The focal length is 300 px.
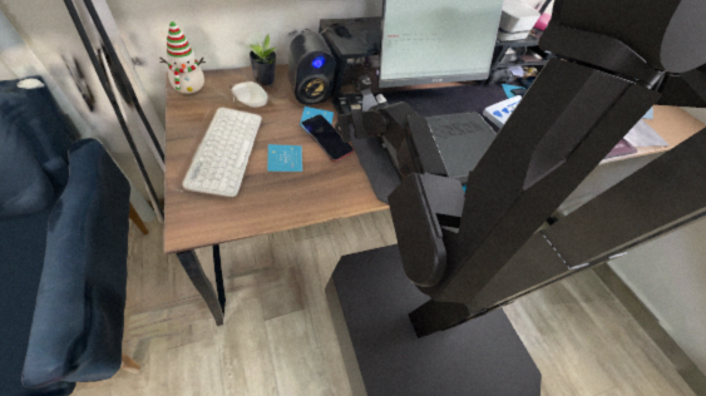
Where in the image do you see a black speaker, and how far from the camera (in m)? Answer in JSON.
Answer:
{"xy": [309, 45], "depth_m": 0.763}

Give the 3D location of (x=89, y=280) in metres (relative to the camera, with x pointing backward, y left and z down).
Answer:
(-0.650, 0.639, 0.196)

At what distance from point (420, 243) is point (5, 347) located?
3.319ft

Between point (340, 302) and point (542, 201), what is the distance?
2.914 feet

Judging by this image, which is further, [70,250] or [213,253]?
[213,253]

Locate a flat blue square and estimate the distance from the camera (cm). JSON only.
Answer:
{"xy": [294, 154], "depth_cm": 77.1}

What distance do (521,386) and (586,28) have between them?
3.857ft

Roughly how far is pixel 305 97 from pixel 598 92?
70.1 cm

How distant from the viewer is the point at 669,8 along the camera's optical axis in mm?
251

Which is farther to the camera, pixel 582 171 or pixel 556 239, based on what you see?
pixel 556 239

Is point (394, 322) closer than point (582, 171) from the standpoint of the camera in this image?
No

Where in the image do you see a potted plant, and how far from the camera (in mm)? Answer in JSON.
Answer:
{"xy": [266, 54], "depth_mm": 839}

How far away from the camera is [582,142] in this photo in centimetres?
32.3

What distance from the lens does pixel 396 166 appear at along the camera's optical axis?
0.800 m

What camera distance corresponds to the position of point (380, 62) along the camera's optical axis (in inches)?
32.14

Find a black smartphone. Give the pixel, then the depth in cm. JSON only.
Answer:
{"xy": [326, 134], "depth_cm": 82.4}

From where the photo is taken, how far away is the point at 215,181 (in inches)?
25.98

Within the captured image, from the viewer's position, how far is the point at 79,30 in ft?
1.915

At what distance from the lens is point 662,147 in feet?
3.755

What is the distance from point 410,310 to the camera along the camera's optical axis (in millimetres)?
1179

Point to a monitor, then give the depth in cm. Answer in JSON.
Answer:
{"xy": [462, 33], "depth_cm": 89.2}

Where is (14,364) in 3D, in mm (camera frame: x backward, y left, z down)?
(-639, 813, 395)
